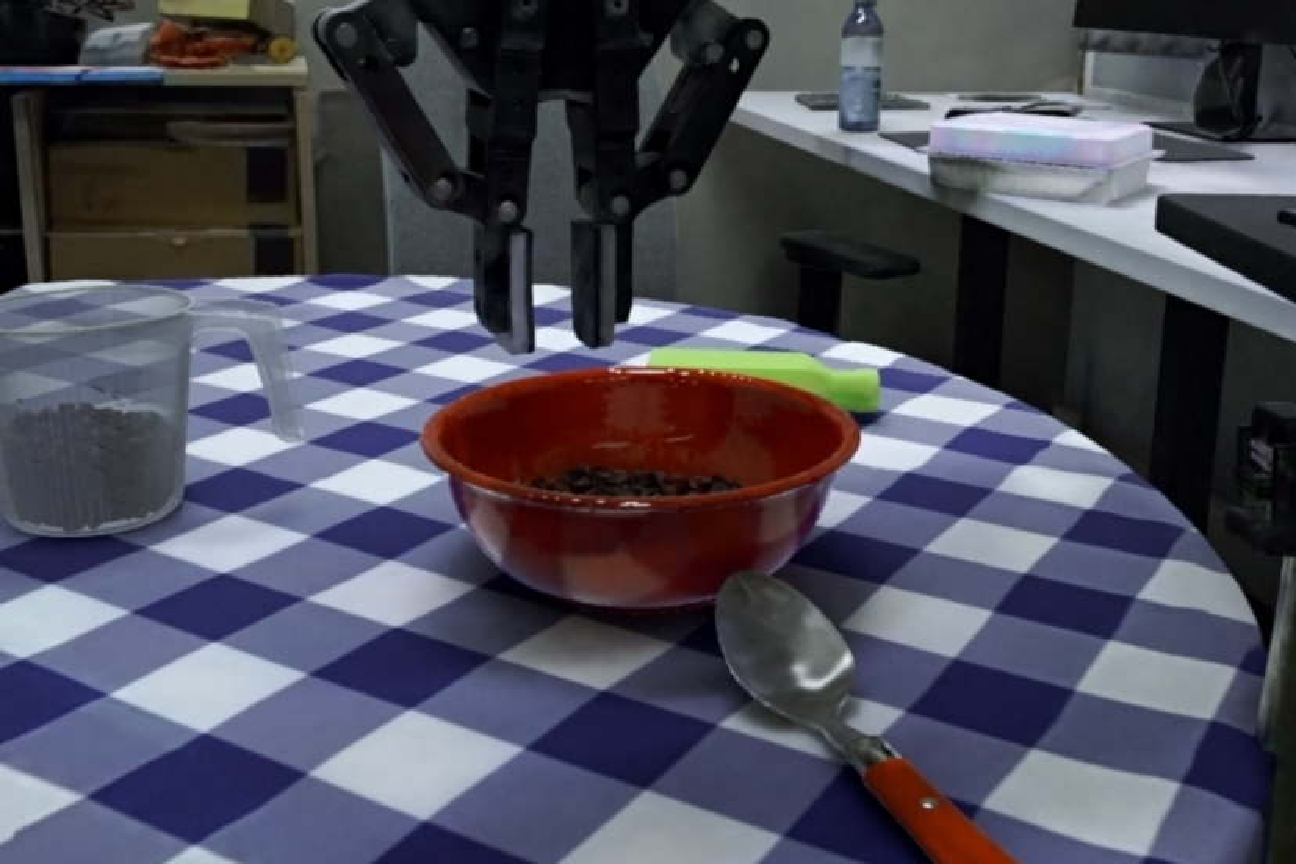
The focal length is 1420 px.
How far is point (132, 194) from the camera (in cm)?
191.1
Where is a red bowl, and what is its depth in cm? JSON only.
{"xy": [795, 451], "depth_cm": 57.9}
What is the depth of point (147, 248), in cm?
191.0
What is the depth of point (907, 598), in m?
0.527
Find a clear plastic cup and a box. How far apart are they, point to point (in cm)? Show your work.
Clear plastic cup: pixel (80, 410), depth ≈ 53.8 cm
Box: pixel (1112, 162), depth ≈ 140.2 cm
Offset in the image plane ≈ 60.6 cm
Depth offset = 140.2 - 53.8 = 86.4 cm
Distance = √(offset in the image plane² + depth offset²) = √(60.6² + 86.4²) = 105.5 cm
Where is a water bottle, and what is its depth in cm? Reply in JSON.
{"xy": [852, 99], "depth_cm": 192.7}
